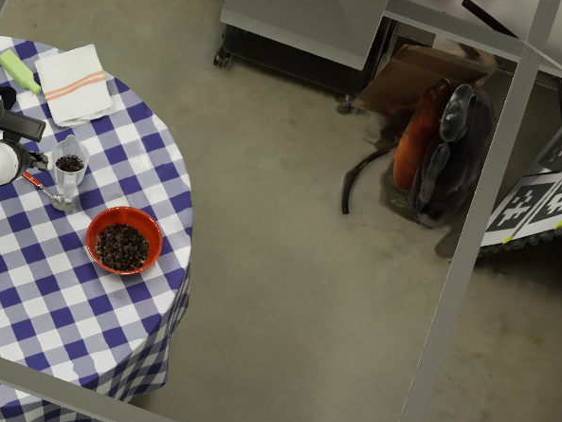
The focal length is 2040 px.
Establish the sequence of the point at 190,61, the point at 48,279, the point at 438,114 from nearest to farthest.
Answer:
1. the point at 48,279
2. the point at 438,114
3. the point at 190,61

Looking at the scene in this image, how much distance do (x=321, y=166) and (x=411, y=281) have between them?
0.401m

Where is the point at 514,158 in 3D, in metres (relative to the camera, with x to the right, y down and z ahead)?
(0.628, -0.140, 5.529)

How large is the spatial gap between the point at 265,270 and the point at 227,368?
0.297 meters

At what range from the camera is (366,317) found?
17.208 ft

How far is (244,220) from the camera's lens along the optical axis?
5.333m

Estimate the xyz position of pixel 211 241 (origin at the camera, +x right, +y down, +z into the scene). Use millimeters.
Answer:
(-179, 79, 5291)

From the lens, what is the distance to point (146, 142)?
4554mm

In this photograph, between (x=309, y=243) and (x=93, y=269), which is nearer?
(x=93, y=269)

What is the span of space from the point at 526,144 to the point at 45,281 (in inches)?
67.15

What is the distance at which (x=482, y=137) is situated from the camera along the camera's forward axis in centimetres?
516.4

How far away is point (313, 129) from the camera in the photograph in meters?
5.492

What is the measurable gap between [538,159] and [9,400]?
6.099 feet

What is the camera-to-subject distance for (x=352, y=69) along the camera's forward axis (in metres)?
5.360

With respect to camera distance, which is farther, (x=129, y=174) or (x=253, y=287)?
(x=253, y=287)

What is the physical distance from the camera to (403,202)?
5.420 meters

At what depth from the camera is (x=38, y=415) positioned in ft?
14.040
